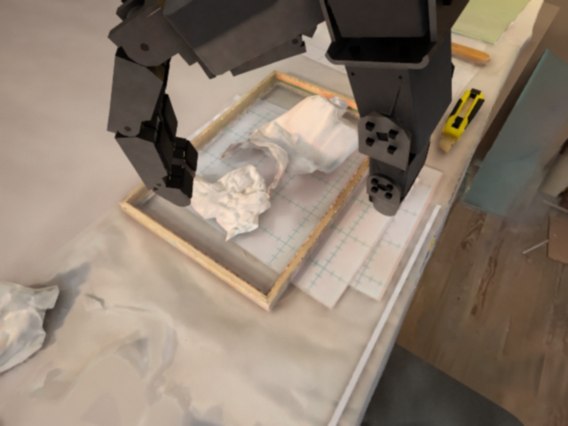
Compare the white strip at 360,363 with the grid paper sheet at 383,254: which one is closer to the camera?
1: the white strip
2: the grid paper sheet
1
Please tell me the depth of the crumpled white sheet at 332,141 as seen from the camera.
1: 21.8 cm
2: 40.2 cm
2
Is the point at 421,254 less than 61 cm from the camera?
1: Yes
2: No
1
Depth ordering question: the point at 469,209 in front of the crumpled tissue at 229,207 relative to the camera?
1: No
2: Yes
1
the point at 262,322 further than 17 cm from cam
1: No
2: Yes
2
